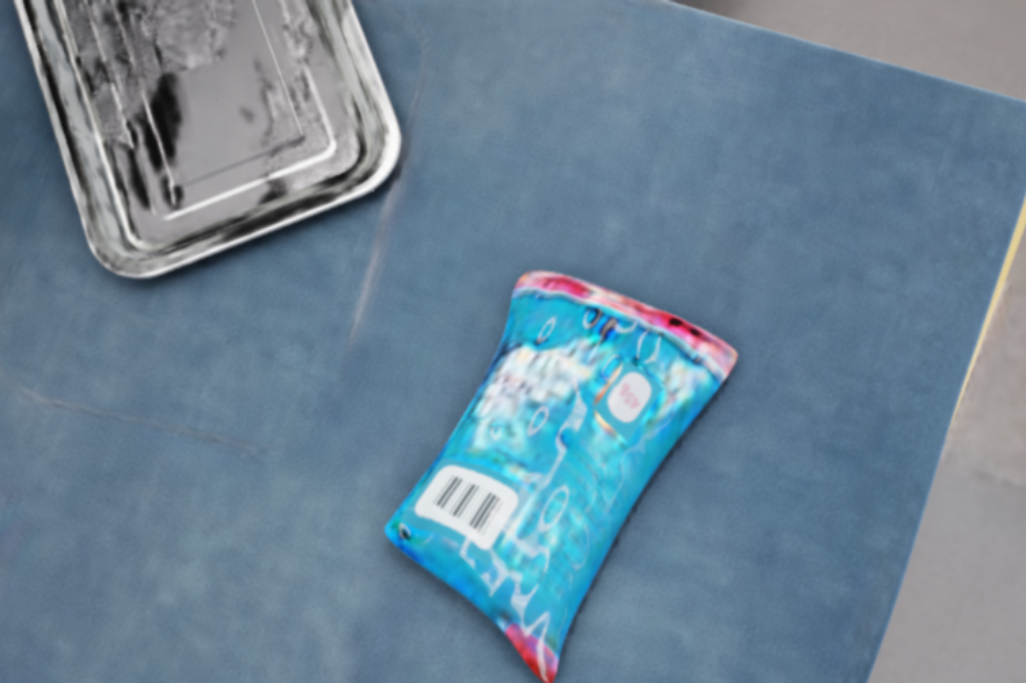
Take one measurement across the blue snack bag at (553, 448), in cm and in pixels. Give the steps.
Real size ≈ 17.9 cm
Edge pixels: (467, 600), (638, 301)
Apparent size = √((638 - 467)² + (600 - 301)²) = 344 px
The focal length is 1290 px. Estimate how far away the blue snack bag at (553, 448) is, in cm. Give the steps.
Depth = focal length × real size / apparent size = 1290 × 17.9 / 344 = 67.1 cm
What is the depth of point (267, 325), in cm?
72.1
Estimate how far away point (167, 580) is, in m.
0.693
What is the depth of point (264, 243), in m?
0.732
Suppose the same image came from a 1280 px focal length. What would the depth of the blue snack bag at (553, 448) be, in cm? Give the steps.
Depth = focal length × real size / apparent size = 1280 × 17.9 / 344 = 66.6 cm
